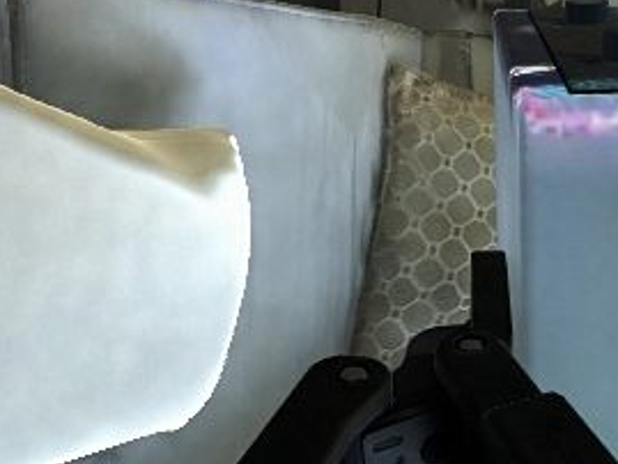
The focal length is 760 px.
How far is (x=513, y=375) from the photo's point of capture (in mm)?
112

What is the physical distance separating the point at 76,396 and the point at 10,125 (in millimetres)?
165

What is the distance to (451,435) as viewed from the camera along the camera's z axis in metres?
0.12

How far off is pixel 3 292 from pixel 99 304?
0.07 m

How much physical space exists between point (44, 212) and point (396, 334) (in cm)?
72.1

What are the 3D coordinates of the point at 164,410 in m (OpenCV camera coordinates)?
(-0.098, 0.126, 0.590)

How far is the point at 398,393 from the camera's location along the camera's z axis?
123 millimetres

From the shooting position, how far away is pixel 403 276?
43.81 inches

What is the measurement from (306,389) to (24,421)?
38.8 cm

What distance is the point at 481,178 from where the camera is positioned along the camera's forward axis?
111.6 centimetres

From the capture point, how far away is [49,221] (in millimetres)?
463

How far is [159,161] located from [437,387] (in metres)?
0.47

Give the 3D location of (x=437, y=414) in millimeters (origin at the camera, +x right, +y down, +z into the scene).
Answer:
(20, 29, 120)

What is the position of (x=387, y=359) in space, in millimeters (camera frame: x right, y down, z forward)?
(117, 185, 1119)

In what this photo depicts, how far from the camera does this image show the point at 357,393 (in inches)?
4.52

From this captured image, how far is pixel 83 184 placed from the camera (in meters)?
0.49

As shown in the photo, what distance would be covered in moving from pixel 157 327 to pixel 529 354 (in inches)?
17.51

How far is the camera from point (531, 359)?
13.2 centimetres
